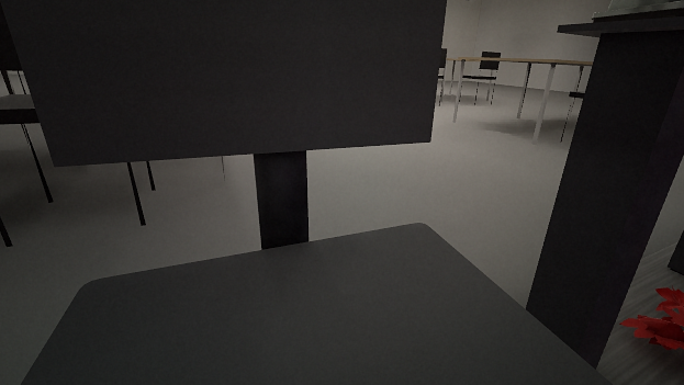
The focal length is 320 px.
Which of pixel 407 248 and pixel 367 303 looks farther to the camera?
pixel 407 248

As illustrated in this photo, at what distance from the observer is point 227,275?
0.373 metres

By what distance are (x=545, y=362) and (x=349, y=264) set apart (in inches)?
8.43

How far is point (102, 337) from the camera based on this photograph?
30.0cm

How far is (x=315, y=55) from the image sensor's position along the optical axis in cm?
33.8

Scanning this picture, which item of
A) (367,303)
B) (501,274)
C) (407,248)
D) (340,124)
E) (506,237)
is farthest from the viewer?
(506,237)

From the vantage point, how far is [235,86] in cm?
32.8

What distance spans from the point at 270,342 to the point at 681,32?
0.679 meters

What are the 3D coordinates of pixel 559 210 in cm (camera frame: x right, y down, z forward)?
(46.0, 3.7, 62.8)

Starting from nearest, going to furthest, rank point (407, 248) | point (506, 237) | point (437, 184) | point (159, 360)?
point (159, 360)
point (407, 248)
point (506, 237)
point (437, 184)

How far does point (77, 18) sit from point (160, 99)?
0.080 metres

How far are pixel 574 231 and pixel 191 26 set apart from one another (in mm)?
722

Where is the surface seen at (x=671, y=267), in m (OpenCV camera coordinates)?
(1.236, 0.280, 1.084)

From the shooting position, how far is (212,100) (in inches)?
12.86

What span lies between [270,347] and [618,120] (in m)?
0.637

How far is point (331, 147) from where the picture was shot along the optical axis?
0.384 metres

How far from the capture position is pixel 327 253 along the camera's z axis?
1.345 ft

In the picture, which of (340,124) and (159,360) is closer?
(159,360)

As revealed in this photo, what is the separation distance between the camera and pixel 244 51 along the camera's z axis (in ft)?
1.041

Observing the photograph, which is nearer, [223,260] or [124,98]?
[124,98]

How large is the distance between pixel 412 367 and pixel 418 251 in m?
0.171

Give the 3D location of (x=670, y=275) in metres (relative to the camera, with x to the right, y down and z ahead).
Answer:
(1.200, 0.304, 1.058)

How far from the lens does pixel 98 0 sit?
0.897 ft
